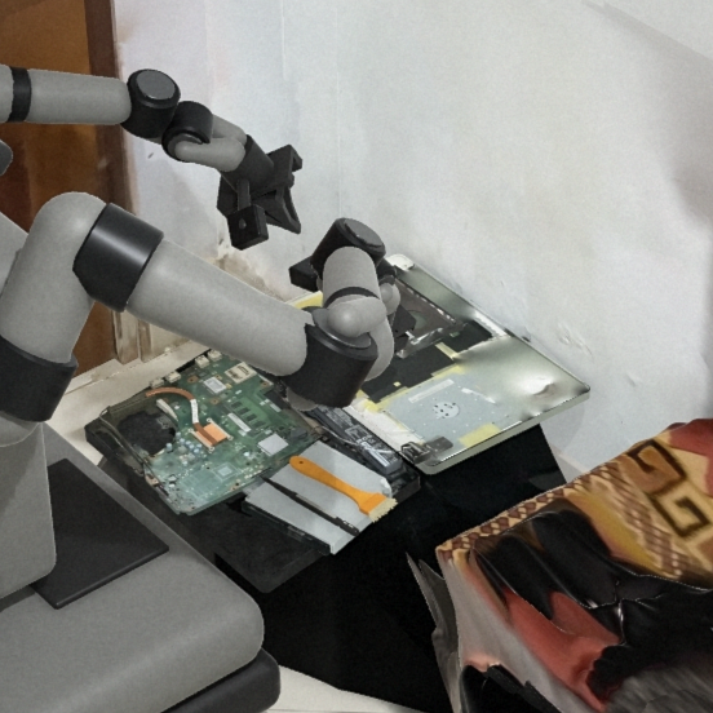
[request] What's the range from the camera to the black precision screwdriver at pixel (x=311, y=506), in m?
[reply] 2.92
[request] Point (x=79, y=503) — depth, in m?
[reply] 2.98
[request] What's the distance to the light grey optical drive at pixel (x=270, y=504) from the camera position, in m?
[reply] 2.94
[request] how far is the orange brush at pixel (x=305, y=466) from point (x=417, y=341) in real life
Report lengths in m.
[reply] 0.27
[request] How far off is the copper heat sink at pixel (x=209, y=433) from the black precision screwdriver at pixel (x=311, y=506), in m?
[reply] 0.19
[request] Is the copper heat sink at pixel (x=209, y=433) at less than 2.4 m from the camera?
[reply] No.
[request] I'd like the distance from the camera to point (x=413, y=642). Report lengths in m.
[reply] 2.96
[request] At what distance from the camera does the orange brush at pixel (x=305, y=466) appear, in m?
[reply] 2.98
